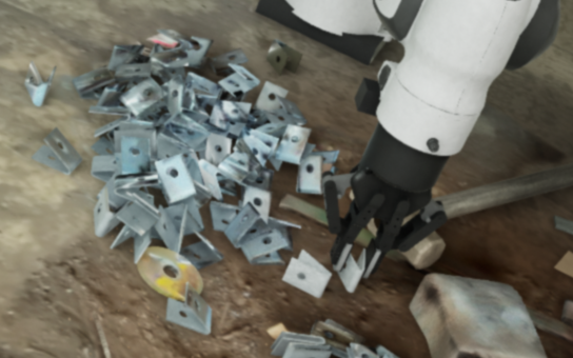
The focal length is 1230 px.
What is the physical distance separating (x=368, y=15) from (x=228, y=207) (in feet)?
1.533

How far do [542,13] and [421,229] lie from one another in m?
0.237

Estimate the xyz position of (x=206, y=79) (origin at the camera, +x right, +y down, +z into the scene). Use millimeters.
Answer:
(-91, -114, 1418)

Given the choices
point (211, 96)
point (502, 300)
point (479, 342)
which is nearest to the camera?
point (479, 342)

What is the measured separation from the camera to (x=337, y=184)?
1.194 meters

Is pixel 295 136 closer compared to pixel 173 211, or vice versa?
pixel 173 211

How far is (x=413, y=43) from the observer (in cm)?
112.1

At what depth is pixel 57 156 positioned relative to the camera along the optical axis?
46.96 inches

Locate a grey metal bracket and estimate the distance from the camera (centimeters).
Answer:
(349, 278), 123.9 centimeters

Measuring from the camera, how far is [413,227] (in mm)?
1245

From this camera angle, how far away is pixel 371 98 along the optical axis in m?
1.210

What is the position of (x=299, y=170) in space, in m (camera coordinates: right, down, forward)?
(0.015, -0.010, 1.368)

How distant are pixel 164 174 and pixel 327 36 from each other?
0.536 meters

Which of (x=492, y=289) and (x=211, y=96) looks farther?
(x=211, y=96)

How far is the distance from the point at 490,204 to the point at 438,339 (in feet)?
0.886

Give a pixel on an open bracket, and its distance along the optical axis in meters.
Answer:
[218, 112], 1.362 meters

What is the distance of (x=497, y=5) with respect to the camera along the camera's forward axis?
1064mm

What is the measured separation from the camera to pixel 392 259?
1329mm

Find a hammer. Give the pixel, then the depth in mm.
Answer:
[469,202], 1398 mm

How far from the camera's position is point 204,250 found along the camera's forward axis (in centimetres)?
121.5
